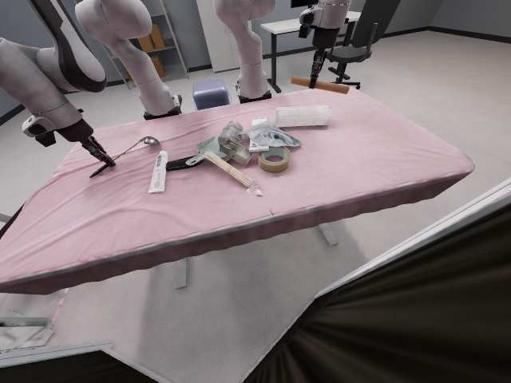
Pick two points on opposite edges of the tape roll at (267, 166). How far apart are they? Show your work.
True size: about 10.1 cm
Edge pixels: (258, 159), (290, 159)
Size in pixels = 290 - 258 = 32 px
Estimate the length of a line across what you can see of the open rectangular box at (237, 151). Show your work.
True size: about 10.9 cm
Edge pixels: (222, 142), (249, 159)
Size in pixels = sqrt((249 - 222)^2 + (159 - 142)^2) = 32 px
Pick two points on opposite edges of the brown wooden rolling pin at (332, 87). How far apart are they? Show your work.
True size: about 12.2 cm
Edge pixels: (315, 84), (348, 90)
Size in pixels = sqrt((348 - 315)^2 + (90 - 84)^2) = 34 px
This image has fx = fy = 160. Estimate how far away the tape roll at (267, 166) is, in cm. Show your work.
Depth = focal length * true size / size in pixels = 160 * 10.1 / 32 = 50.5 cm
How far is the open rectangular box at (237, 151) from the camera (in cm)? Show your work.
Depth = focal length * true size / size in pixels = 160 * 10.9 / 32 = 54.5 cm
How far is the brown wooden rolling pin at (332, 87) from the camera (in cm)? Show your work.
Depth = focal length * true size / size in pixels = 160 * 12.2 / 34 = 57.4 cm
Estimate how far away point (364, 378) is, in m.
0.137
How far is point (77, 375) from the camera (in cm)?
59.2
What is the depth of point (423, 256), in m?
0.220
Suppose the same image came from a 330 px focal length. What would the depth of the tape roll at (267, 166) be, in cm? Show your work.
Depth = focal length * true size / size in pixels = 330 * 10.1 / 32 = 104.2 cm
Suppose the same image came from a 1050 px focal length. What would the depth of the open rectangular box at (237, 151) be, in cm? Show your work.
Depth = focal length * true size / size in pixels = 1050 * 10.9 / 32 = 357.7 cm
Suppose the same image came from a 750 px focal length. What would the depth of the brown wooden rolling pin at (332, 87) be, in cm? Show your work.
Depth = focal length * true size / size in pixels = 750 * 12.2 / 34 = 269.1 cm
